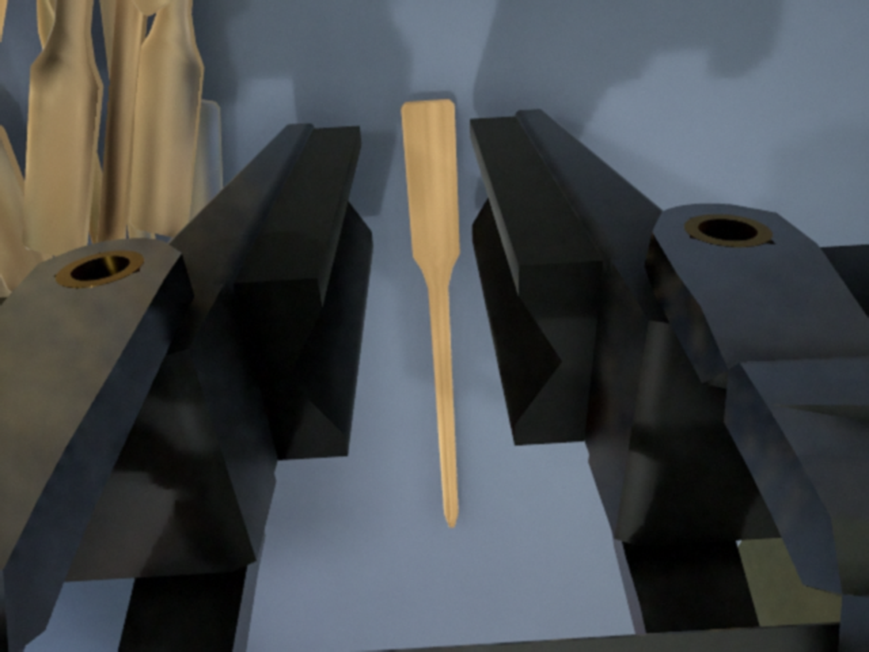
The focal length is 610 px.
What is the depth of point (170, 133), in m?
0.100
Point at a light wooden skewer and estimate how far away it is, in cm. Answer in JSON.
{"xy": [436, 242], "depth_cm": 11.6}
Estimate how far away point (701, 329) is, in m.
0.036
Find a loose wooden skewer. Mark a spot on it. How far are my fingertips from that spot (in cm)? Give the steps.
Where the fingertips would meet: pixel (419, 190), depth ≈ 10.4 cm
Loose wooden skewer: pixel (60, 151), depth ≈ 9.5 cm
Forward = object depth − fingertip depth = 9.5 − 10.4 = -0.9 cm
Right of the fingertips ≈ -5.5 cm
Down from the fingertips ≈ -0.4 cm
Straight-line distance = √(forward² + right² + down²) = √((-0.9)² + (-5.5)² + (-0.4)²) = 5.6 cm
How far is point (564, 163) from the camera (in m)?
0.075
